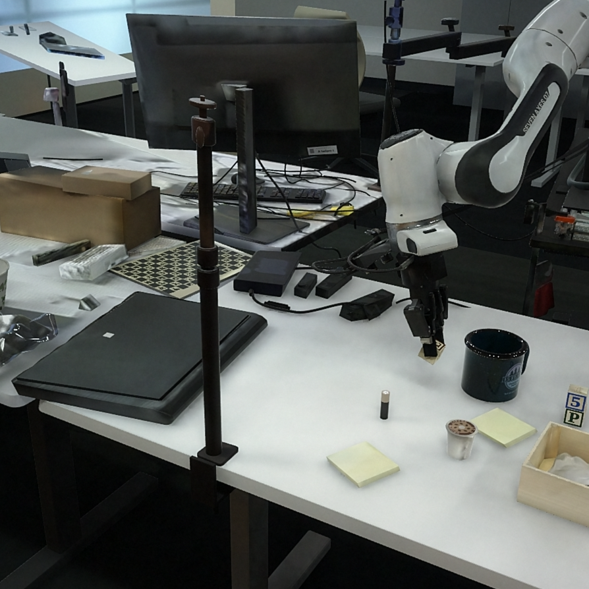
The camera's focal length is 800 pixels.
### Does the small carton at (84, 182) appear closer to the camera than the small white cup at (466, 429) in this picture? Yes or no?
No

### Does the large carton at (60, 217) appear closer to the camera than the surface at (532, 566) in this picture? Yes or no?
No

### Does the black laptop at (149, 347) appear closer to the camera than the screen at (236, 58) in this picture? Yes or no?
Yes

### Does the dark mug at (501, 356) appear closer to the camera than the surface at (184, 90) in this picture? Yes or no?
Yes

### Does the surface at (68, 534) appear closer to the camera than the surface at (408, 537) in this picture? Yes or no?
No

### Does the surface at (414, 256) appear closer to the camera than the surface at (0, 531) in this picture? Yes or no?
Yes

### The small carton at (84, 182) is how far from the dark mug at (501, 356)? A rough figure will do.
Straight line: 1.1 m.

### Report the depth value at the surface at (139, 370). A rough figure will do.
Approximately 1.4 m.

